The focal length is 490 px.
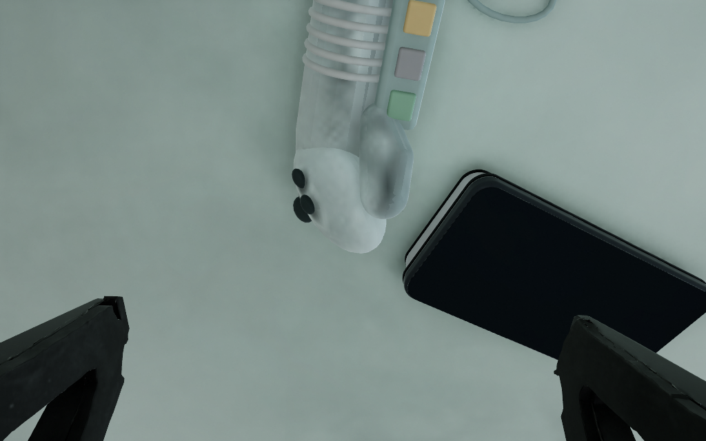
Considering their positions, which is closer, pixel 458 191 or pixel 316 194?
pixel 316 194

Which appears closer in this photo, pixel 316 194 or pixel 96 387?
pixel 96 387

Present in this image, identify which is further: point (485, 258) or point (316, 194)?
point (485, 258)

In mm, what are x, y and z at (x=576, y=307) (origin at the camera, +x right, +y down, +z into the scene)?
(120, 47, 264)

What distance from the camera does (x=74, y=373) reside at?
0.082 meters

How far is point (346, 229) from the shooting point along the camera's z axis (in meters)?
0.199

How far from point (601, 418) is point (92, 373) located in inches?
3.64

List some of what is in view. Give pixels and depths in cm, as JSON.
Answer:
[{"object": "black phone", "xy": [529, 275], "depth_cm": 25.3}]

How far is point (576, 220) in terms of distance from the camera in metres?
0.240

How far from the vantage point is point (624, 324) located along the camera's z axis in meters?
0.269

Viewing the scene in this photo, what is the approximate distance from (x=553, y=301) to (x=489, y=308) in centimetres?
3.4

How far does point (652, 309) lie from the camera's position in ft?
0.860

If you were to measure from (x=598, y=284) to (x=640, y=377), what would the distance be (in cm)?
20.1

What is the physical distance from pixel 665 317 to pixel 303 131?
21.7 centimetres

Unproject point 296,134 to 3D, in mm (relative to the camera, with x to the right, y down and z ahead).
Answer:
(-24, -37, 213)

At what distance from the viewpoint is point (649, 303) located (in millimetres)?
260

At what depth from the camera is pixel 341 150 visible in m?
0.201

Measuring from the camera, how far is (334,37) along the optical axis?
0.180 metres
